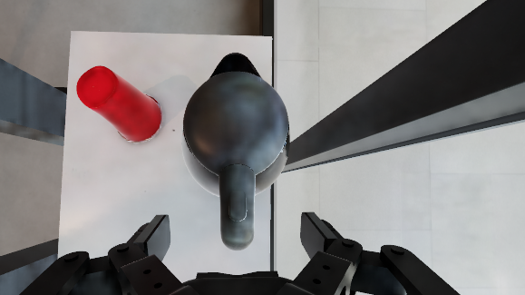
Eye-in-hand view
gripper aperture needed for the red cup at (129,106)?
1) 4.5 cm 2) 7.0 cm
2
Which one is deeper in the image, the black kettle or the red cup at (129,106)?
1) the red cup 2) the black kettle
1
Estimate, in the real 3D scene, the distance from the red cup at (129,106) to the black kettle at (244,131).
1) 38.3 cm 2) 22.5 cm
2
